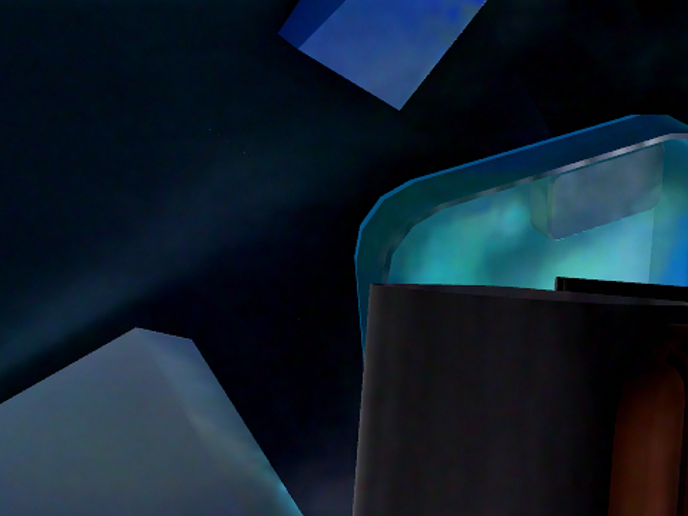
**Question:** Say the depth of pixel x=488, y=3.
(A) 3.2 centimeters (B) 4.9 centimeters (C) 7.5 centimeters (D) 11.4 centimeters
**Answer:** D

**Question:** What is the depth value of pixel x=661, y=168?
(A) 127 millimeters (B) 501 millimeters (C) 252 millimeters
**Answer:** A

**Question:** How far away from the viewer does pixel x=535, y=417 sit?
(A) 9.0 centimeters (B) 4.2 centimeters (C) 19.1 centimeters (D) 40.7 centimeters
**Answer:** B

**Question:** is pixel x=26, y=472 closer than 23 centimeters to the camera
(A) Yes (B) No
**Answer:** A

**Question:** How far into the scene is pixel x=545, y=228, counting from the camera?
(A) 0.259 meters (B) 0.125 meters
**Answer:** B

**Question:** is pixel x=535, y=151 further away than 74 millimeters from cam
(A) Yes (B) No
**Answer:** A

